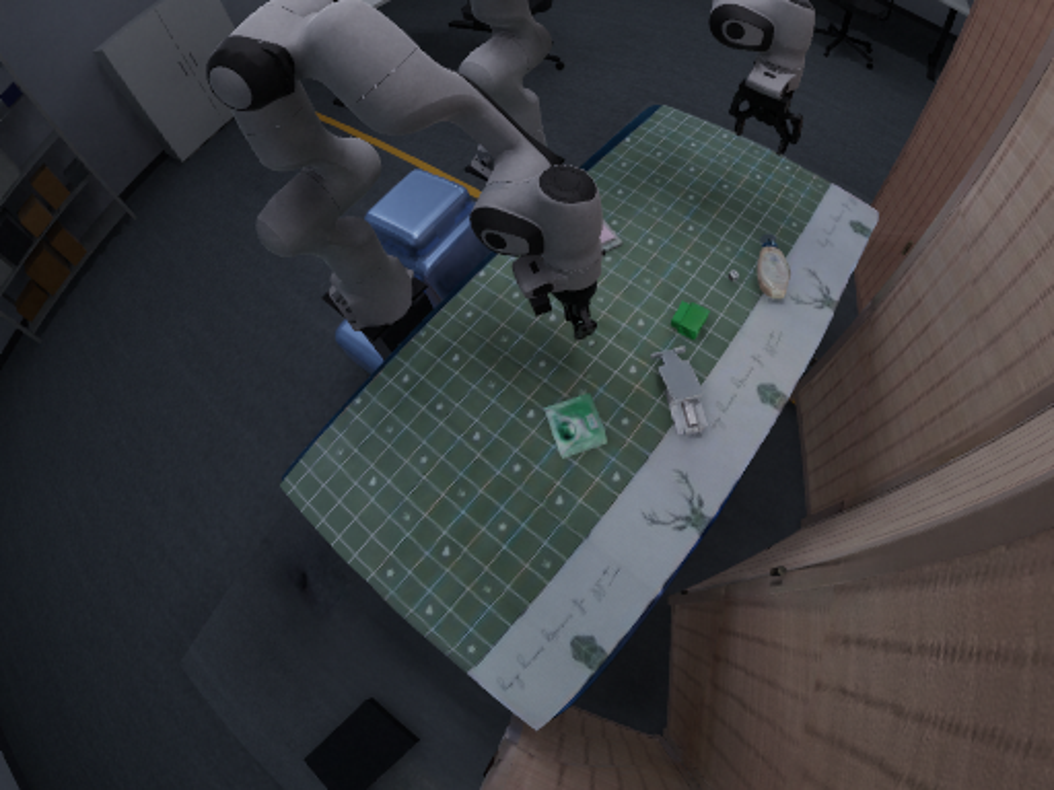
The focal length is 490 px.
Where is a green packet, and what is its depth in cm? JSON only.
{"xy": [577, 428], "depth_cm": 87.9}
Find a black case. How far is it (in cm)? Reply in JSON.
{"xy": [371, 753], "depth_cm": 124.8}
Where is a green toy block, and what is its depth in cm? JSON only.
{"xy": [684, 319], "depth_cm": 91.7}
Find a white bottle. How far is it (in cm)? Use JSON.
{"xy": [777, 266], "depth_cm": 92.8}
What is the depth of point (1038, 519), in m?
0.183
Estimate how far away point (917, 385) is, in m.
0.838
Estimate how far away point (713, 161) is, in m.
1.132
